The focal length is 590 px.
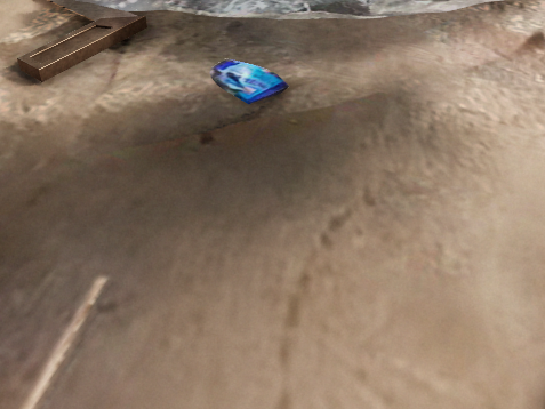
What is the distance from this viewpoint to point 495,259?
285 mm

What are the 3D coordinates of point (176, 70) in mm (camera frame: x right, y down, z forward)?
(-65, -91, 394)

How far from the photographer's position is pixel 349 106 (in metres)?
0.369

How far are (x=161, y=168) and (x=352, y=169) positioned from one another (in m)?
0.106

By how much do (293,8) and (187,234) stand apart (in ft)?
0.617

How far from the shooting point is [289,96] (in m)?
0.375

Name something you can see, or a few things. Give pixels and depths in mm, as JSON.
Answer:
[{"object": "try square", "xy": [66, 47], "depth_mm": 395}, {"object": "small blue fragment", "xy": [254, 90], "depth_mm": 373}]

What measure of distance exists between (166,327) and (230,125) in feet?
0.469

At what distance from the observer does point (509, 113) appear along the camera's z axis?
0.368 meters

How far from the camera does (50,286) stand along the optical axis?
26.7 cm

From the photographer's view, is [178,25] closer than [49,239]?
No

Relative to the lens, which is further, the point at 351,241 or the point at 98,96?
the point at 98,96

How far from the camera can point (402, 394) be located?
0.235m

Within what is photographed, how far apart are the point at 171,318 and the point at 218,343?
24 millimetres

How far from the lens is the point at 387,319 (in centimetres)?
26.0

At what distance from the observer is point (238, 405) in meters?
0.230

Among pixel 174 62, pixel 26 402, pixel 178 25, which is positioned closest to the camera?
pixel 26 402

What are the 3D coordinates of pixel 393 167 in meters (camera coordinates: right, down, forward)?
(0.067, -0.021, 0.330)
